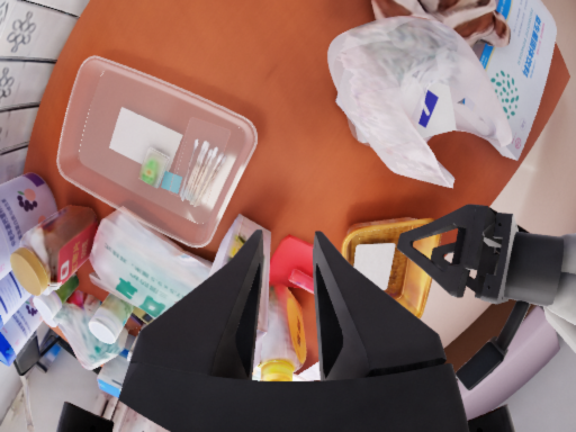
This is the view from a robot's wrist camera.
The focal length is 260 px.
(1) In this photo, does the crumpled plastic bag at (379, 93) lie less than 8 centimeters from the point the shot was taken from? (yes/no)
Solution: no
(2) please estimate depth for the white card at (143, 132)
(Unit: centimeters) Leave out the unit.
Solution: 27.3
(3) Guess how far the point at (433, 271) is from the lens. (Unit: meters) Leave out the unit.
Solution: 0.171
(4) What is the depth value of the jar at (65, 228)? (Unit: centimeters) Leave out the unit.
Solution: 24.8
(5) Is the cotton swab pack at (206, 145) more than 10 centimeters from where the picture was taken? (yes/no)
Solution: yes
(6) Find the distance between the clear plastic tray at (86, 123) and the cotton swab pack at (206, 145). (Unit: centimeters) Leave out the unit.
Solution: 18.9
